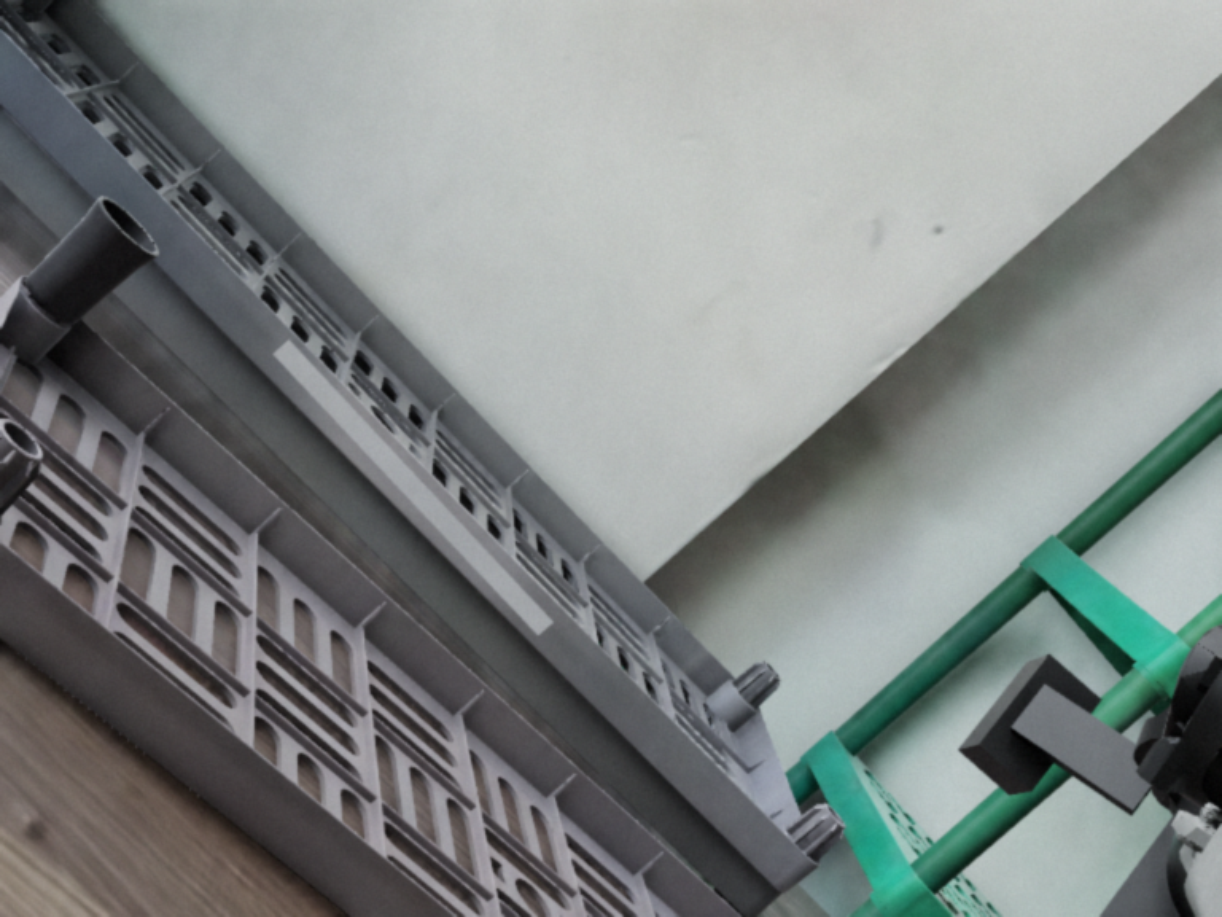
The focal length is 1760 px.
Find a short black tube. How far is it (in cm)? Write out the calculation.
Location: (77, 271)
Opposite edges: (45, 310), (136, 219)
Apparent size = sqrt((136 - 45)^2 + (310 - 219)^2) = 129 px
Actual size ≈ 4.6 cm
Depth = focal length * actual size / apparent size = 1760 * 4.6 / 129 = 62.8 cm
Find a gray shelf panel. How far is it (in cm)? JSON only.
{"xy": [525, 586], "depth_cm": 74.6}
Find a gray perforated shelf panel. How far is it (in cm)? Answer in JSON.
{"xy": [301, 827], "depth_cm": 49.6}
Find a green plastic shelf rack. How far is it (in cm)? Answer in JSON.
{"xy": [901, 862], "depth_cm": 94.3}
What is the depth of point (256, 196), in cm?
89.4
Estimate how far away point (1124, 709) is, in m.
0.92
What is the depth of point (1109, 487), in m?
1.09
